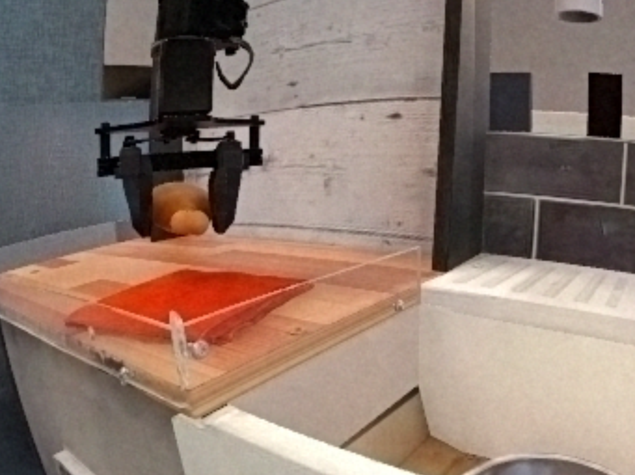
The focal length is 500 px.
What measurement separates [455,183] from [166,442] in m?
0.23

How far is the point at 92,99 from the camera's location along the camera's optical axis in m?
0.53

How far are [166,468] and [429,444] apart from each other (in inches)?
6.35

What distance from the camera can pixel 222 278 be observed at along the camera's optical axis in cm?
29.0

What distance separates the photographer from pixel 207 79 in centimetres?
25.1

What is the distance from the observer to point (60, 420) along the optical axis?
319 mm

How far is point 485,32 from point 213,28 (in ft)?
0.66

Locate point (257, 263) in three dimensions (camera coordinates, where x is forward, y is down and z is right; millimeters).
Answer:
(367, 18, -44)

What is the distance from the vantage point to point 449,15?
0.982ft

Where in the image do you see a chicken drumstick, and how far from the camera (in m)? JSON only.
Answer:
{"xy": [174, 209], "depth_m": 0.279}

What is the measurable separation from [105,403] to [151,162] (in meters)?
0.14

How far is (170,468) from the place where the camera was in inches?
8.45

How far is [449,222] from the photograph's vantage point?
30.9 cm

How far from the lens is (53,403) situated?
0.32 meters

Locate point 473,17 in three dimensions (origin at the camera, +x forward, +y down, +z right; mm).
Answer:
(321, -161, 102)
